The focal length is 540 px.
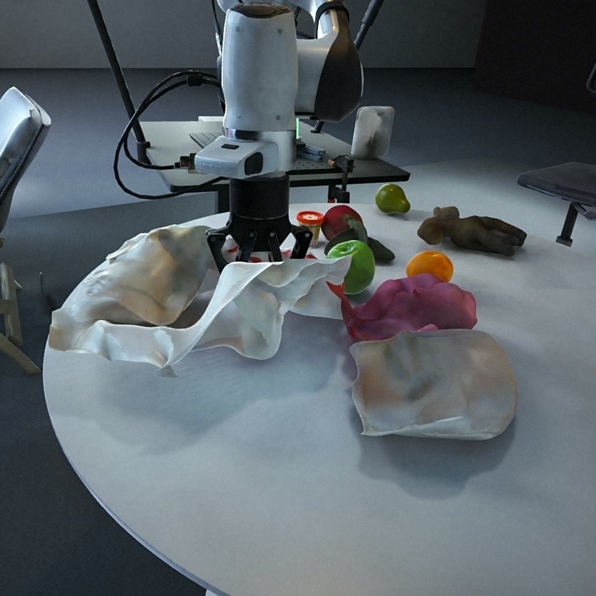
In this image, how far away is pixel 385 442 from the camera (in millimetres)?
574

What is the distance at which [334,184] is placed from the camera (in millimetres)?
1286

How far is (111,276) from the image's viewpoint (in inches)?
26.76

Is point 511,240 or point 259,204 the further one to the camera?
point 511,240

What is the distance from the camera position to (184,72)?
0.648 meters

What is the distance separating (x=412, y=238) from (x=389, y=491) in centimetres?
67.0

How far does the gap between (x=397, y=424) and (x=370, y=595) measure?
0.171 metres

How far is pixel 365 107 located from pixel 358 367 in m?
0.981

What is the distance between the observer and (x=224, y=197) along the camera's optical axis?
6.453 ft

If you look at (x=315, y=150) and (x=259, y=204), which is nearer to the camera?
(x=259, y=204)

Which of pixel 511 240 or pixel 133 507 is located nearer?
pixel 133 507

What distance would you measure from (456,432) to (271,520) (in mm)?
199

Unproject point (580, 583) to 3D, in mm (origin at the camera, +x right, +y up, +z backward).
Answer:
(232, -234, -443)

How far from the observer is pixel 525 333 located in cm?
79.3

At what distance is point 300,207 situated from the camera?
121.8cm

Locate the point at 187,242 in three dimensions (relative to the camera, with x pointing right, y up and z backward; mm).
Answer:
(-156, 78, -767)

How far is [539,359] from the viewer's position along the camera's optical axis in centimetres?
73.3

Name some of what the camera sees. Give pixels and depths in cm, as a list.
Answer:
- green pear (392, 202): 117.6 cm
- cloth (455, 387): 59.7 cm
- white rounded block (381, 119): 142.6 cm
- brown plush toy (476, 228): 102.8 cm
- tall wheeled seat (567, 188): 181.6 cm
